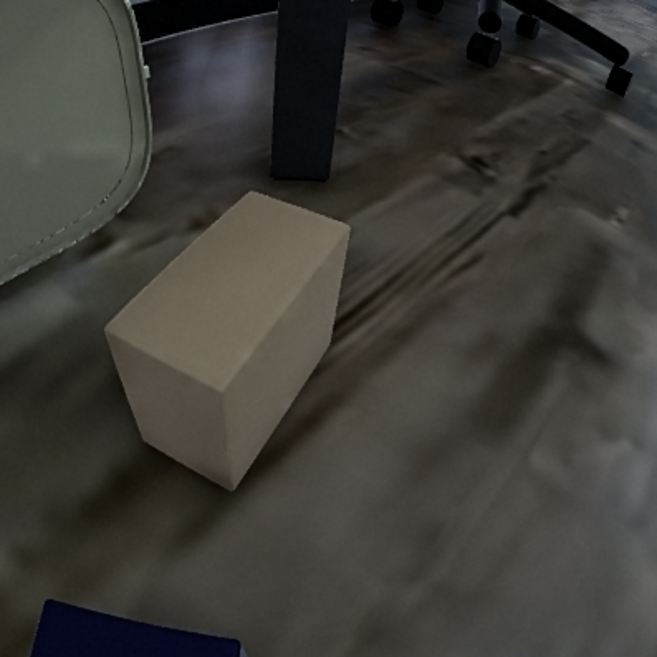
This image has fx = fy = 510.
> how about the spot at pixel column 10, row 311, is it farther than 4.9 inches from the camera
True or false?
true
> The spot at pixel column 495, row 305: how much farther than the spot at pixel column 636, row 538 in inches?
Depth difference is 4.4 inches.
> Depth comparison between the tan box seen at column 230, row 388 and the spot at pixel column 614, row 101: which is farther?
The spot at pixel column 614, row 101 is more distant.
